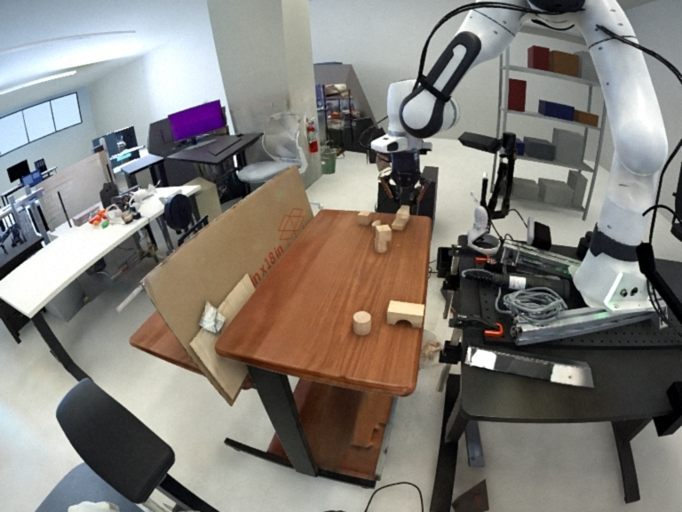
depth at the cardboard backdrop at (x=265, y=232) - 73.5 cm
depth reading for the white ringed controller at (x=479, y=228) - 79.1 cm
shallower of the black cylinder at (x=554, y=283) and the surface at (x=376, y=470) - the black cylinder at (x=554, y=283)
the surface at (x=203, y=233) range from camera - 55.2 cm
